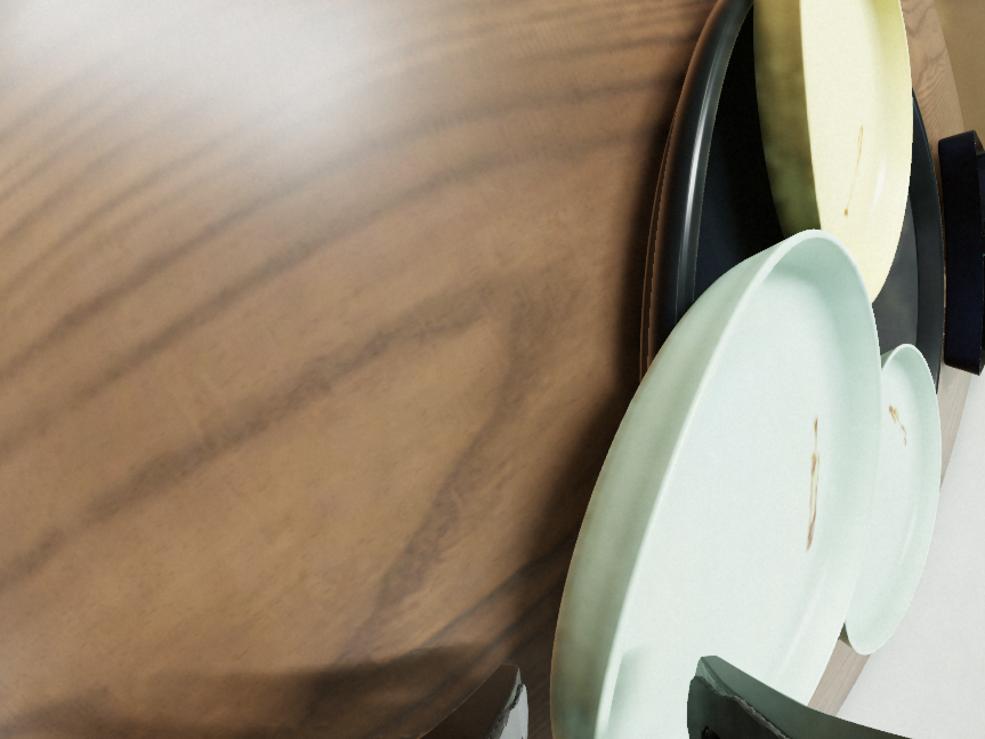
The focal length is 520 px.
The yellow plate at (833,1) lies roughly 24.9 centimeters from the fingertips.
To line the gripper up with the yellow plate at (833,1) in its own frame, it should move 10.7 centimeters right and 20.1 centimeters up.
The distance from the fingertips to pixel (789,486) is 10.3 centimeters.
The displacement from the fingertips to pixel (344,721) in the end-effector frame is 5.8 centimeters left, 2.7 centimeters down and 1.0 centimeters forward.
